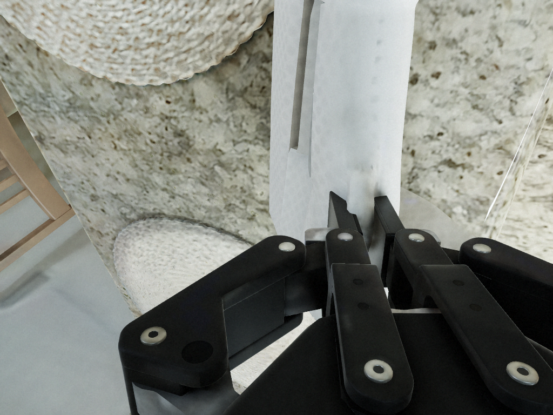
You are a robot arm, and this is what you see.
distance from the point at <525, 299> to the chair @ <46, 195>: 1213 millimetres.
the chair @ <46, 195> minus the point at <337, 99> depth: 958 millimetres.
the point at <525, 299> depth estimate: 112 millimetres.
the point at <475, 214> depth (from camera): 298 millimetres.
